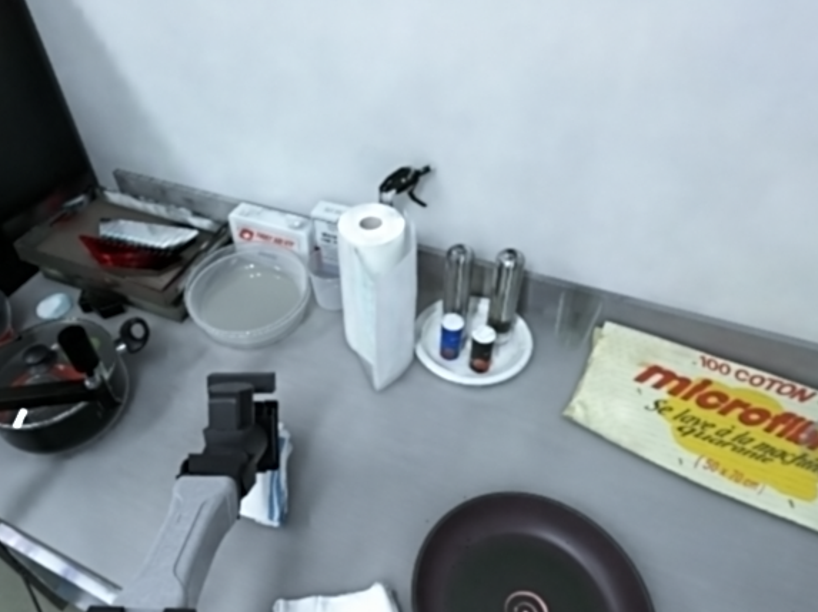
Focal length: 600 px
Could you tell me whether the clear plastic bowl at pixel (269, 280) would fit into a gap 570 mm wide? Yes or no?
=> yes
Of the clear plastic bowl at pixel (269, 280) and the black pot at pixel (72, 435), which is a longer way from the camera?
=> Ranking the clear plastic bowl at pixel (269, 280) and the black pot at pixel (72, 435) by depth, the farther comes out as the clear plastic bowl.
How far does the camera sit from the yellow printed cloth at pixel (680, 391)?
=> The z-distance from the camera to the yellow printed cloth at pixel (680, 391) is 1073 mm.
